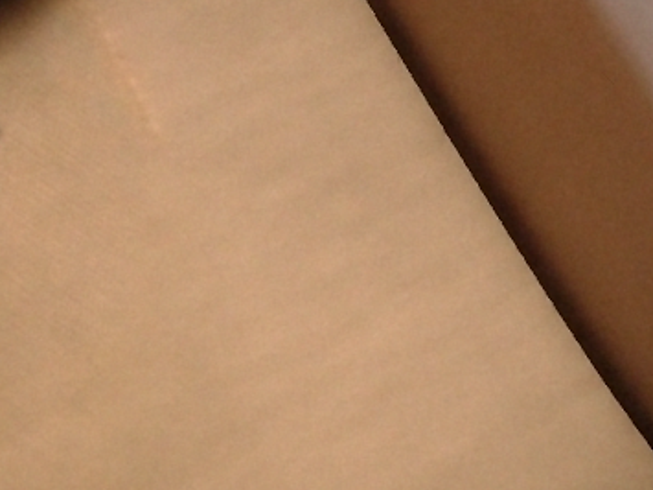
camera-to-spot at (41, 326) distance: 0.24 metres
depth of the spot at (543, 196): 0.24 metres
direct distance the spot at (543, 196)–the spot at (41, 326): 0.09 metres
